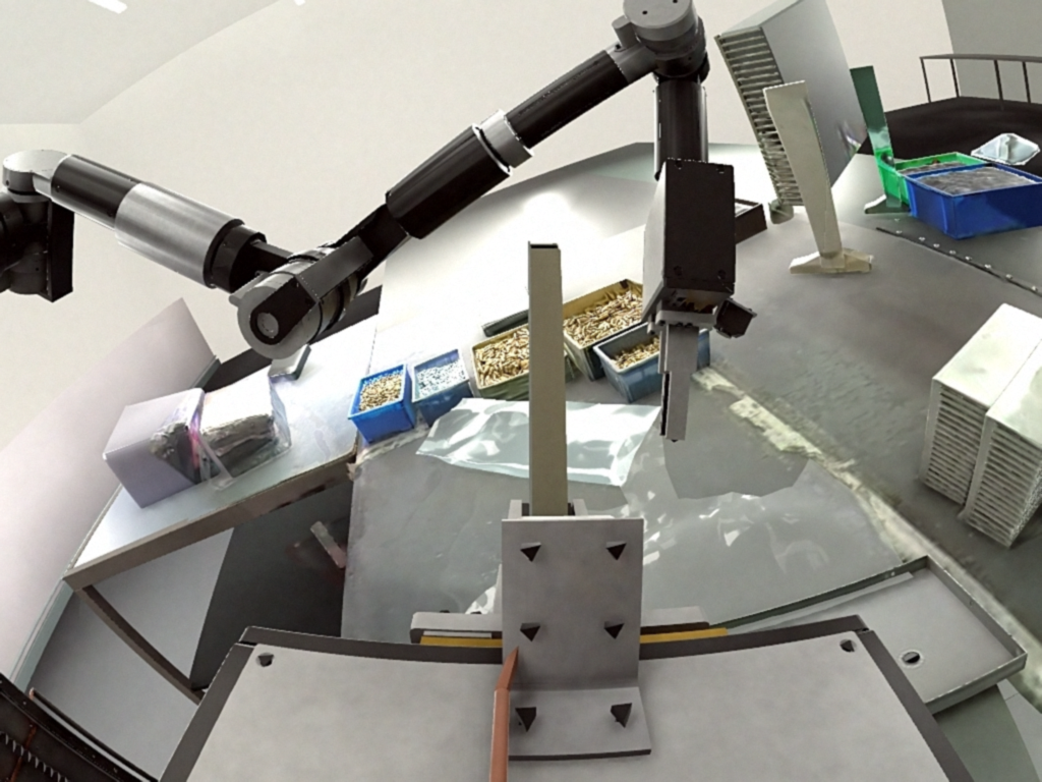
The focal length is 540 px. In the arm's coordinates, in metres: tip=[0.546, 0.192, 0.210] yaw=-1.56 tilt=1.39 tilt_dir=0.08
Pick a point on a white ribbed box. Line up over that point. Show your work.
White ribbed box: at (969, 383)
Where the gripper would land: (650, 742)
Offset right in the image ≈ 0.322 m
Offset up in the image ≈ 0.133 m
Image right, in the arm's axes = (cos(yaw), sin(yaw)) = (cos(-1.56), sin(-1.56)) = (0.011, -1.000)
Image up, in the arm's axes = (-sin(yaw), cos(yaw)) = (1.000, 0.011)
Move = offset right · image right + offset up · image up = 0.322 · (0.011, -1.000) + 0.133 · (1.000, 0.011) = (0.137, -0.321) m
New position = tip + move = (0.546, 0.192) + (0.137, -0.321) = (0.683, -0.129) m
Length of the move = √(0.137² + (-0.321)²) = 0.349 m
Already lined up (within 0.02 m)? 0.349 ≥ 0.02, so no
